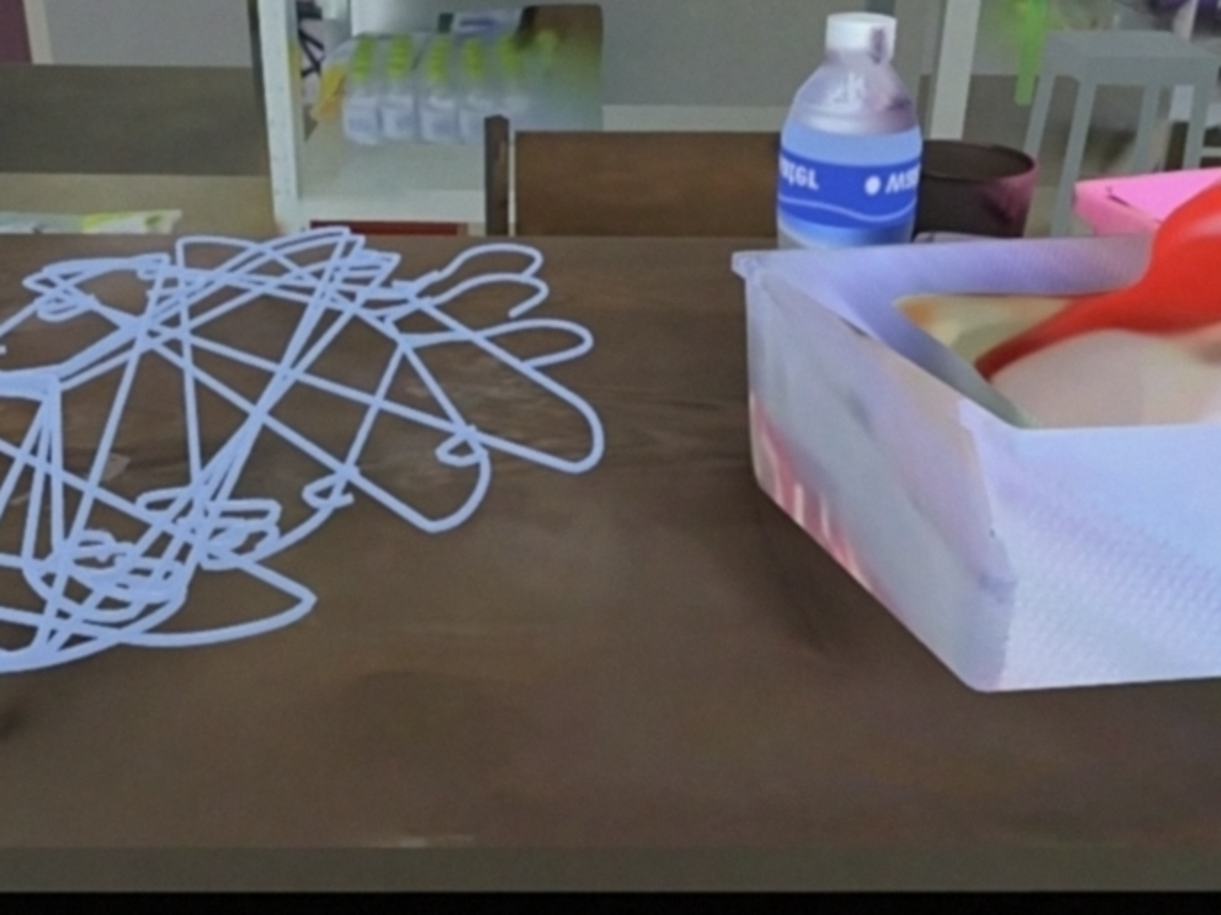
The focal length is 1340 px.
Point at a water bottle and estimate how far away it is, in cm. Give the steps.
Location: (858, 180)
Edge pixels: (780, 154), (919, 162)
Apparent size = √((919 − 780)² + (162 − 154)²) = 139 px
True size ≈ 6.7 cm
Distance = focal length × true size ÷ apparent size = 1340 × 6.7 ÷ 139 = 64.6 cm
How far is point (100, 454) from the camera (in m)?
0.627
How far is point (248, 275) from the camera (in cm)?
88.3
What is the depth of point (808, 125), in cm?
64.2
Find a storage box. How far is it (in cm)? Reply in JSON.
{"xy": [962, 422], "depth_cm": 48.5}
